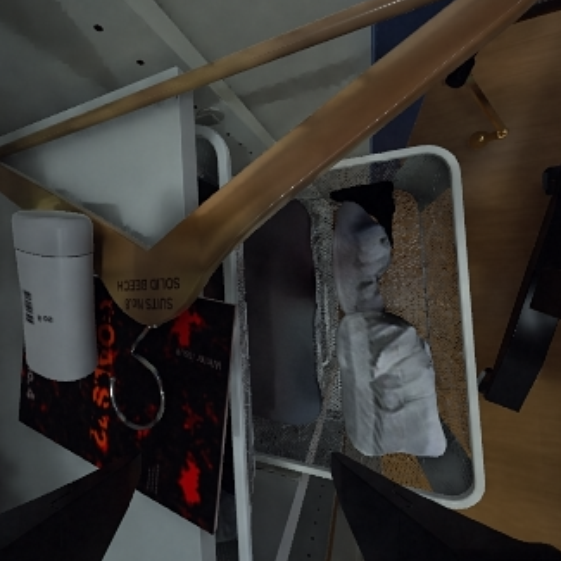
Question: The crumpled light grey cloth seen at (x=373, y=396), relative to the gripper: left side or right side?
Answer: I'm going with right.

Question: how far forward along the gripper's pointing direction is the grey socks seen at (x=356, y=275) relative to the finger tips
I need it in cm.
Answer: About 29.4 centimeters along the axis.

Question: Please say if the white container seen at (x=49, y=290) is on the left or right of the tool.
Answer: Left, that's it.

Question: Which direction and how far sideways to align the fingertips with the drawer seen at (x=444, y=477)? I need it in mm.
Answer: 264 millimeters to the right or so.

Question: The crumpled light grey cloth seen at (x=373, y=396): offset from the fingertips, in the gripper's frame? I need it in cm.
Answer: In the end effector's own frame, reaching the crumpled light grey cloth seen at (x=373, y=396) takes a move of 18.6 centimeters to the right, 10.7 centimeters down and 26.9 centimeters forward.

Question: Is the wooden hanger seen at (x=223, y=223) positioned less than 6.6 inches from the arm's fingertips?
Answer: Yes.

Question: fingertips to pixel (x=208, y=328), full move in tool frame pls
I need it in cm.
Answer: The fingertips will meet pixel (x=208, y=328) after a gripper-frame move of 1.9 centimeters to the left, 4.9 centimeters up and 4.3 centimeters forward.

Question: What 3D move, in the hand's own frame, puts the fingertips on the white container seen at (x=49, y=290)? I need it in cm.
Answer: You'd move 11.5 centimeters to the left, 7.3 centimeters up and 4.1 centimeters forward.

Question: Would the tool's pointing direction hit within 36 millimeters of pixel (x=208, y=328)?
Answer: No.

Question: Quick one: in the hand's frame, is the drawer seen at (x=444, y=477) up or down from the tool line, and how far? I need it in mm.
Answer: For the arm to point straight at the drawer seen at (x=444, y=477), its up/down shift in the gripper's frame is 198 millimeters down.

